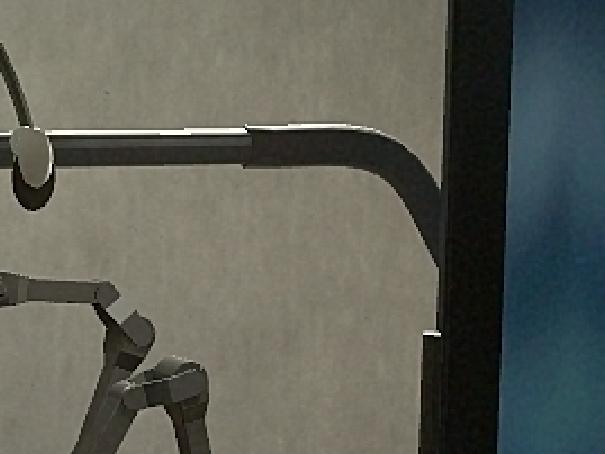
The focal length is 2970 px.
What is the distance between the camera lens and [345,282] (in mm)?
5430

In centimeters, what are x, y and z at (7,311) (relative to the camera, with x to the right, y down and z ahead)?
(-51.0, 14.6, 513.1)

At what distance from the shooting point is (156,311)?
17.261 ft

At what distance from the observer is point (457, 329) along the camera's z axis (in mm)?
2408

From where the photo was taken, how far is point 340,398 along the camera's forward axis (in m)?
5.45

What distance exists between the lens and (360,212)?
17.821 ft

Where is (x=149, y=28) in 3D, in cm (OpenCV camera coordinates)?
(-26.8, -34.8, 520.5)

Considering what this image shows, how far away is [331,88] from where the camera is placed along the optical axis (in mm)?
5381

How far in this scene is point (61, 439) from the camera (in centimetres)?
520.0

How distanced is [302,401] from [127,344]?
2.737ft

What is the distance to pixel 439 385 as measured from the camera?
2409 mm

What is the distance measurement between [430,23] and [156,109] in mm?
569

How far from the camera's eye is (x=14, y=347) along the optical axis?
5143 mm

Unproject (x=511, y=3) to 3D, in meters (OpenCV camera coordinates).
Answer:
(0.168, -0.180, 2.400)
